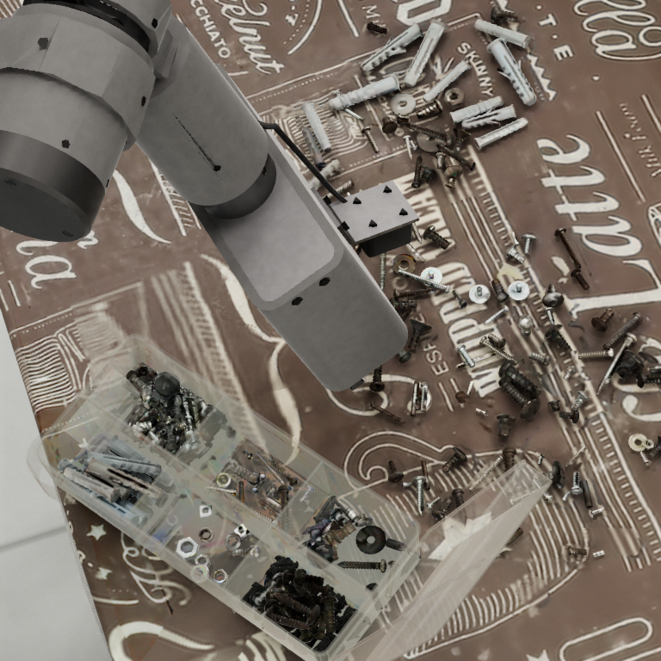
Checking: how far is the surface at (x=123, y=208) from my camera right now?
Answer: Estimated at 1.35 meters.
What's the distance from my viewpoint to the surface at (x=645, y=524)?
Answer: Roughly 1.24 meters from the viewpoint.
Looking at this photo, what's the depth of the surface at (x=378, y=273)?
Answer: The depth is 1.32 meters.
